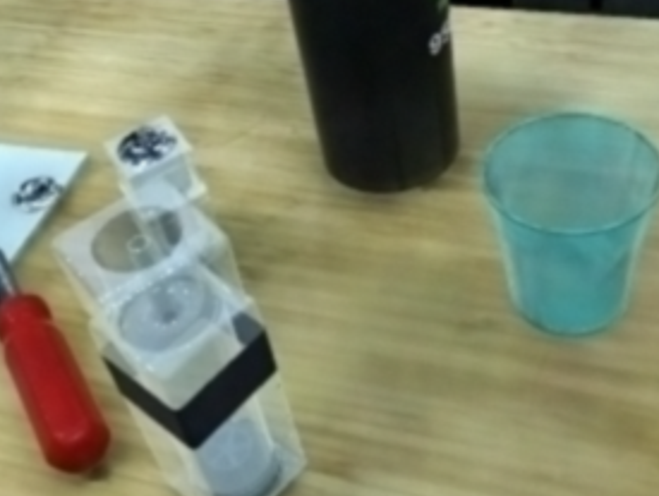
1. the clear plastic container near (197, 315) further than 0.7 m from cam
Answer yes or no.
no
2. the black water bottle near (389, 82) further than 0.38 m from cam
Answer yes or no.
yes
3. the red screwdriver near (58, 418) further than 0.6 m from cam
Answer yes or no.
no
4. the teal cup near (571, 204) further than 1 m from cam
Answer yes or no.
no
